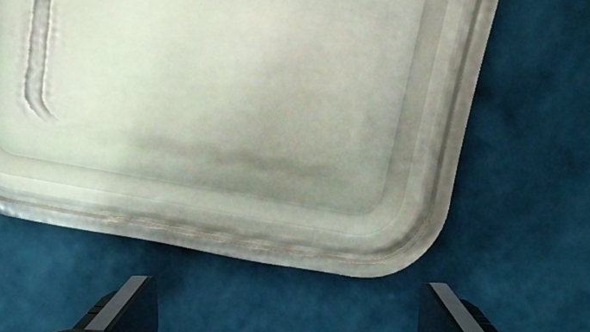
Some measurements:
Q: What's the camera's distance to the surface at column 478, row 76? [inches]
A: Approx. 5.9 inches
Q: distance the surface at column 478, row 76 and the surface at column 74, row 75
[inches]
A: Approx. 5.2 inches
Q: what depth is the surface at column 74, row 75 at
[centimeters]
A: Approx. 14.8 centimeters
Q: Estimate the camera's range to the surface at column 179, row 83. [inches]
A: Approx. 5.8 inches
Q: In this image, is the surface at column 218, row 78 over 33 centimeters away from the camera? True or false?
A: False
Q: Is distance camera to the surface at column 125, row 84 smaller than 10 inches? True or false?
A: True
